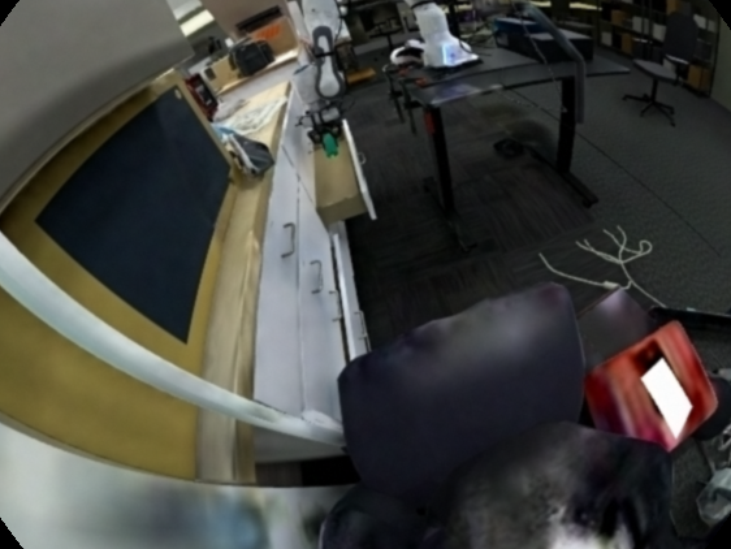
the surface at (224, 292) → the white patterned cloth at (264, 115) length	0.85 meters
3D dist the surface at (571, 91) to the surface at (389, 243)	1.29 meters
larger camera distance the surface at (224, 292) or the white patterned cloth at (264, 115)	the white patterned cloth at (264, 115)
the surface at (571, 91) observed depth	1.06 meters
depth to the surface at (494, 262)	1.35 meters
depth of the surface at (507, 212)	1.50 meters
